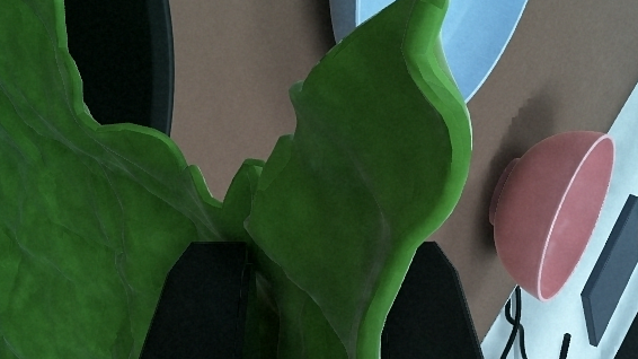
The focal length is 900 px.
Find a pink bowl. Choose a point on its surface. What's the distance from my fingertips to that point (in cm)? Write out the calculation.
Where the fingertips would meet: at (313, 328), depth ≈ 9.1 cm
Pink bowl: at (546, 217), depth ≈ 61.5 cm
Ahead = object depth - fingertip depth = 61.5 - 9.1 = 52.4 cm
Right of the fingertips ≈ 15.2 cm
Down from the fingertips ≈ 2.1 cm
Straight-line distance = sqrt(ahead^2 + right^2 + down^2) = sqrt(52.4^2 + 15.2^2 + 2.1^2) = 54.6 cm
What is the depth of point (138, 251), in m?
0.113
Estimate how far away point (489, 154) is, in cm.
63.9
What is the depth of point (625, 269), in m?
1.240
